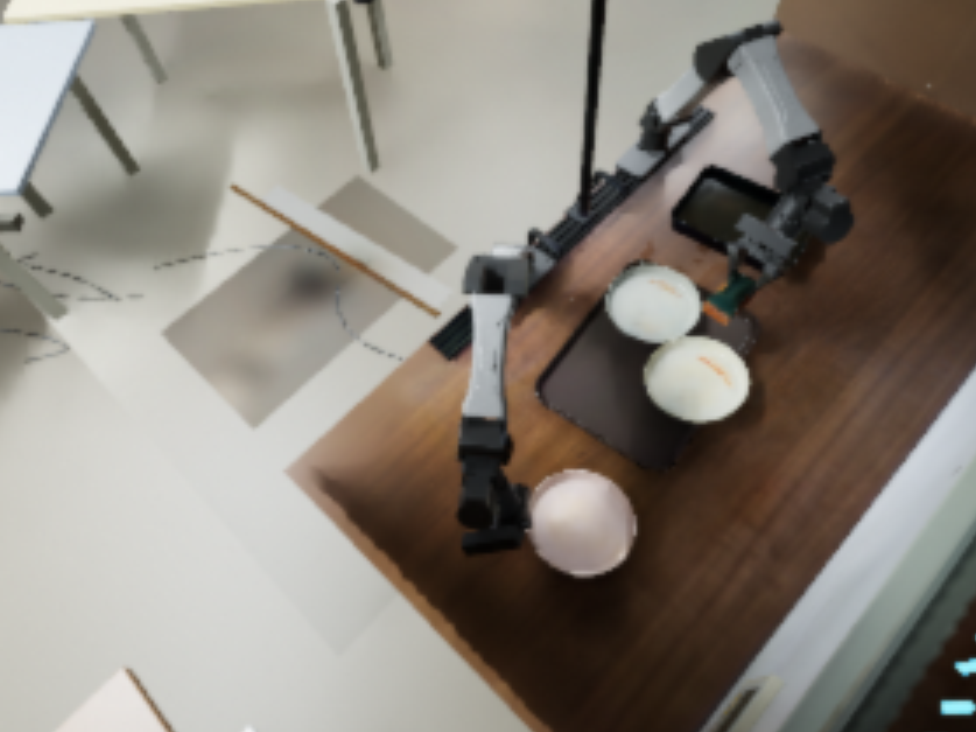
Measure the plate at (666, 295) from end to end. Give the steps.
Real size ≈ 18.9 cm
Endpoints: (605, 304), (699, 304)
Apparent size = 699 - 605 = 94 px
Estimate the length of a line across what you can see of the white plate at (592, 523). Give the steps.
Real size ≈ 18.1 cm
Endpoints: (582, 469), (582, 573)
Apparent size = 573 - 469 = 104 px
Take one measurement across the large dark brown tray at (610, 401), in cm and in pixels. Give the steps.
Real size ≈ 30.2 cm
Endpoints: (567, 340), (692, 439)
Apparent size = √((692 - 567)² + (439 - 340)²) = 159 px
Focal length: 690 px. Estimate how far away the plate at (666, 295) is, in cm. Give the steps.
Distance = focal length · real size / apparent size = 690 · 18.9 / 94 = 138.7 cm
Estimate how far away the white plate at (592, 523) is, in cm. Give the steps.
Distance = focal length · real size / apparent size = 690 · 18.1 / 104 = 120.1 cm
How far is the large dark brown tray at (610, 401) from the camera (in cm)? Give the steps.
Distance = focal length · real size / apparent size = 690 · 30.2 / 159 = 131.1 cm
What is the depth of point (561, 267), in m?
1.485
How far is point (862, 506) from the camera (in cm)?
118.3
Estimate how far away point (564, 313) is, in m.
1.428
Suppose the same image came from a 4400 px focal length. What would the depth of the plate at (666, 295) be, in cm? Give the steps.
Distance = focal length · real size / apparent size = 4400 · 18.9 / 94 = 884.7 cm
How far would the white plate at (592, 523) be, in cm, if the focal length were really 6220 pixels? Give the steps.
Distance = focal length · real size / apparent size = 6220 · 18.1 / 104 = 1082.5 cm
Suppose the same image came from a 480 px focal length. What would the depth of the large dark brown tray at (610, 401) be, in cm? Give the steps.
Distance = focal length · real size / apparent size = 480 · 30.2 / 159 = 91.2 cm
